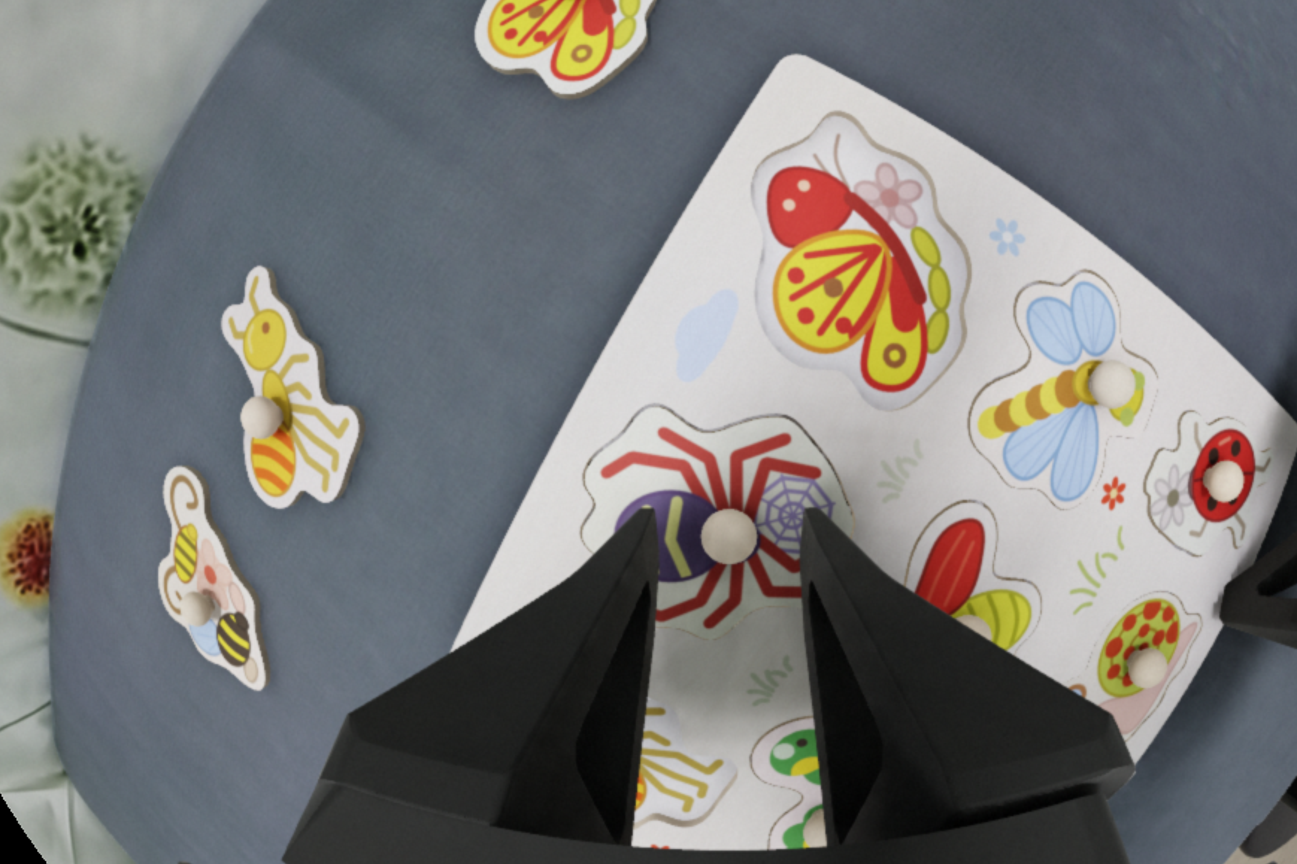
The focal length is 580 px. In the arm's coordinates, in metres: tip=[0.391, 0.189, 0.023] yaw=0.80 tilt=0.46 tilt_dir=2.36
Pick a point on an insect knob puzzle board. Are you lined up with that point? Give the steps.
Insect knob puzzle board: pixel (879, 242)
Spot straight below the gripper: (729, 520)
Offset right in the picture ≈ 0.038 m
Offset up in the picture ≈ 0.065 m
Picture right, in the arm's axes = (cos(yaw), sin(yaw)) = (cos(0.80), sin(0.80)) = (0.697, 0.717)
Picture up, in the arm's axes = (-sin(yaw), cos(yaw)) = (-0.717, 0.697)
Move = offset right · picture right + offset up · picture up = 0.038 · (0.697, 0.717) + 0.065 · (-0.717, 0.697) = (-0.020, 0.073) m
Goal = tip + move = (0.391, 0.189) + (-0.020, 0.073) = (0.371, 0.262) m
Distance to move = √((-0.020)² + 0.073²) = 0.076 m
Lined up (within 0.02 m)? 0.076 ≥ 0.02, so no
